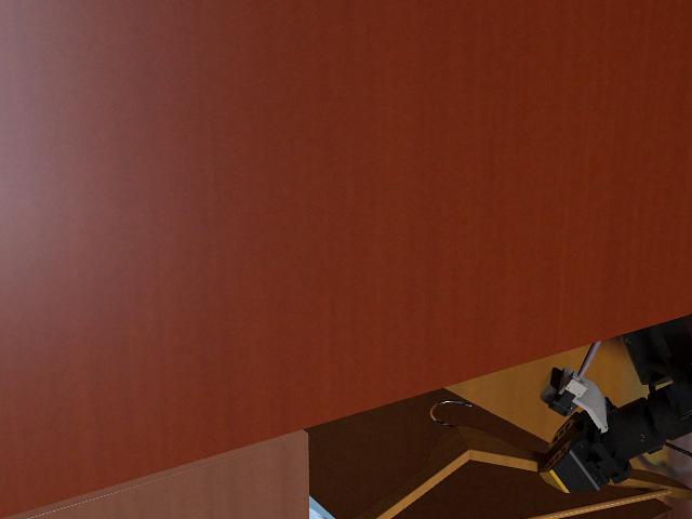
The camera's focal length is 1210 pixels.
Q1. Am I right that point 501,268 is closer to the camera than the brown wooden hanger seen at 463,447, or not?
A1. yes

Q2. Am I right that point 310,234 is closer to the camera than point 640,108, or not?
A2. yes

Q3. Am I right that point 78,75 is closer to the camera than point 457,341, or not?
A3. yes

